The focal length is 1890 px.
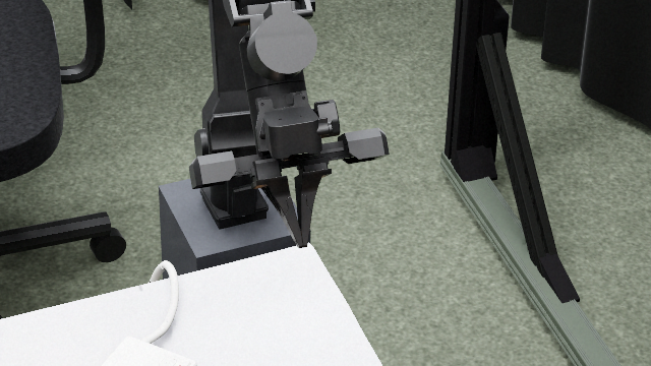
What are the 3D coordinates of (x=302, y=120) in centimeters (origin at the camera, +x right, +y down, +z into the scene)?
(-2.1, -5.7, 173.7)

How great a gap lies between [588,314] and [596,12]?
0.611 m

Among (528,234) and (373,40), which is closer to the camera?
(528,234)

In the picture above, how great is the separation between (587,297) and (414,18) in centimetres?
85.0

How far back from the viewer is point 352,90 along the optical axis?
3532 millimetres

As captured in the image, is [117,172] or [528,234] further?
[117,172]

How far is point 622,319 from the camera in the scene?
3055 mm

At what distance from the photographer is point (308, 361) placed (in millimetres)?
2019

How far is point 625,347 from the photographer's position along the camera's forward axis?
300.5 cm

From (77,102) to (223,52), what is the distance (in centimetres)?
145.1

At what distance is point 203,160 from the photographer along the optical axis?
5.817ft

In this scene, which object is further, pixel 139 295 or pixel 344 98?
pixel 344 98

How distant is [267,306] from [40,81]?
77.3cm

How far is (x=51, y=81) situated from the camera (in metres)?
2.717

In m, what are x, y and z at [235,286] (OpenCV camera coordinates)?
(-0.100, 0.115, 2.109)

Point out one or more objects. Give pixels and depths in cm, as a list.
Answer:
- white power cord (174, 299): 207.8 cm

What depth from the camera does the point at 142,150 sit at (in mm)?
3377

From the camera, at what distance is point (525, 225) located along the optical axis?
3.085 metres
